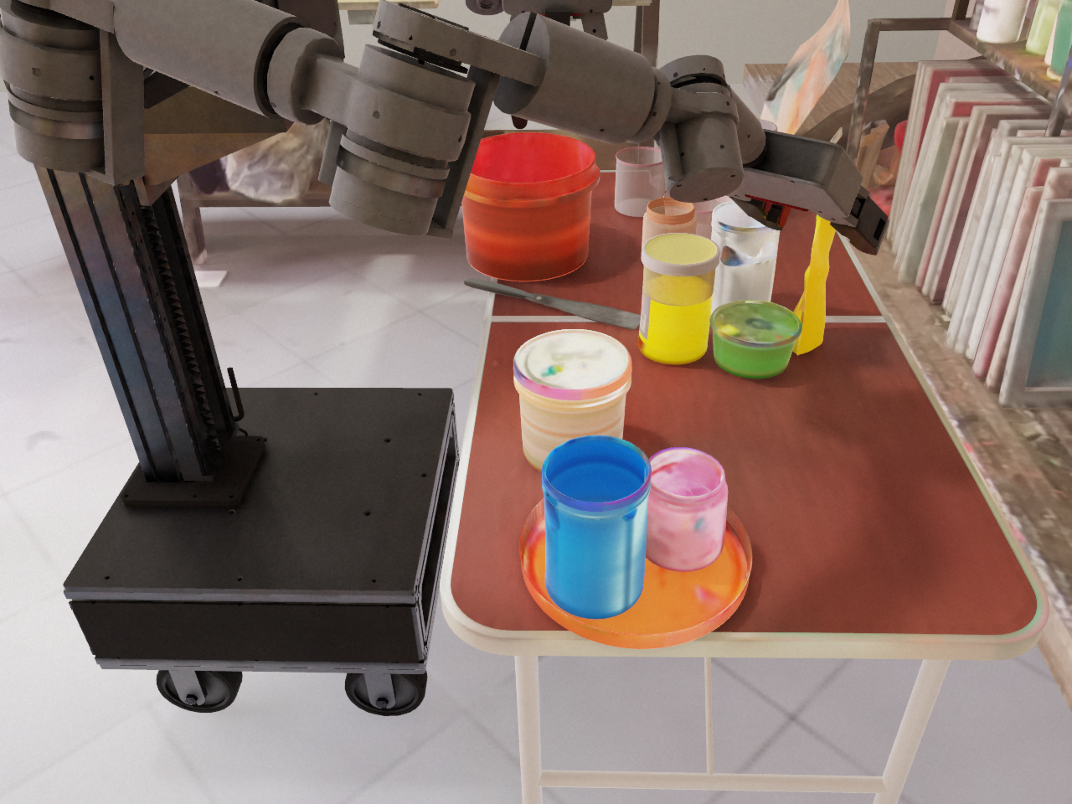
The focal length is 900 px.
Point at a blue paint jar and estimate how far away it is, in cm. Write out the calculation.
Pixel: (598, 528)
Opposite edges: (596, 435), (596, 619)
Size in pixels = 619 - 435 = 184 px
Actual size: about 17.6 cm
Depth = focal length * actual size / size in pixels = 900 * 17.6 / 184 = 86.1 cm
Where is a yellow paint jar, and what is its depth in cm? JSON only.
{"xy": [666, 307], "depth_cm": 118.9}
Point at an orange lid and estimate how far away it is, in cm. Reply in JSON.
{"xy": [662, 605], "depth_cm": 88.1}
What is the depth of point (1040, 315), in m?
2.020
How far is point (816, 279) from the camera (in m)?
1.189
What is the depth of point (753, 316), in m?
1.229
